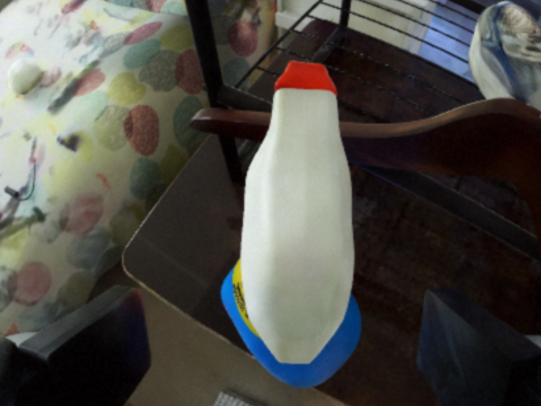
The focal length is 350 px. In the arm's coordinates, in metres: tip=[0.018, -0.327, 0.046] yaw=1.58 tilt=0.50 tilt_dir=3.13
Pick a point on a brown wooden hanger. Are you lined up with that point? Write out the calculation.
Brown wooden hanger: pixel (469, 141)
Going straight down, the gripper lands at: (284, 323)
Gap right in the picture ≈ 0.092 m
Gap up in the picture ≈ 0.086 m
Picture right, in the arm's axes = (cos(yaw), sin(yaw)) = (cos(1.58), sin(1.58)) = (-0.009, 1.000)
Picture up, in the arm's axes = (-sin(yaw), cos(yaw)) = (-1.000, -0.009)
Move = gap right · picture right + gap up · picture up = 0.092 · (-0.009, 1.000) + 0.086 · (-1.000, -0.009) = (-0.087, 0.091) m
Target = tip + move = (0.018, -0.327) + (-0.087, 0.091) = (-0.069, -0.236) m
Distance to move = √((-0.087)² + 0.091²) = 0.126 m
Lined up (within 0.02 m)? 0.126 ≥ 0.02, so no
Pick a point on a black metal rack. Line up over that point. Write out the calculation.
Black metal rack: pixel (217, 91)
Going straight down, the gripper lands at: (284, 323)
Gap right in the picture ≈ -0.055 m
Gap up in the picture ≈ 0.179 m
Picture right, in the arm's axes = (cos(yaw), sin(yaw)) = (cos(1.58), sin(1.58)) = (-0.009, 1.000)
Picture up, in the arm's axes = (-sin(yaw), cos(yaw)) = (-1.000, -0.009)
Move = gap right · picture right + gap up · picture up = -0.055 · (-0.009, 1.000) + 0.179 · (-1.000, -0.009) = (-0.179, -0.057) m
Target = tip + move = (0.018, -0.327) + (-0.179, -0.057) = (-0.161, -0.384) m
Distance to move = √((-0.179)² + (-0.057)²) = 0.188 m
Lined up to begin with (within 0.02 m)? 0.188 ≥ 0.02, so no
